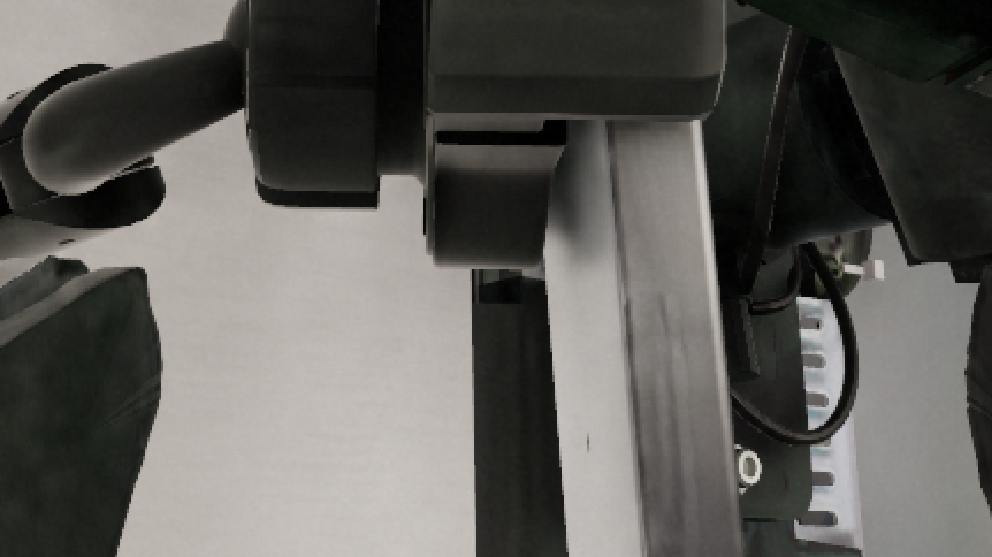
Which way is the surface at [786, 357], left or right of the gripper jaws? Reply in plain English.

Right, no doubt.

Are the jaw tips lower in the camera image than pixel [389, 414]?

No.

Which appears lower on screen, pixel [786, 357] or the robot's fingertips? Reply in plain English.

Pixel [786, 357] is lower in the picture.

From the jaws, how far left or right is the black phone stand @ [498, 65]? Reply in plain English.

That's 0.2 inches to the left.

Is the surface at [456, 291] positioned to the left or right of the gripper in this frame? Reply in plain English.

From what I can see, left.

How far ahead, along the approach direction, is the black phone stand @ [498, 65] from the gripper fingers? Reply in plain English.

It's 0.3 inches.

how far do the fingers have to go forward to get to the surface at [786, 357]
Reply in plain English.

Approx. 7.6 inches.

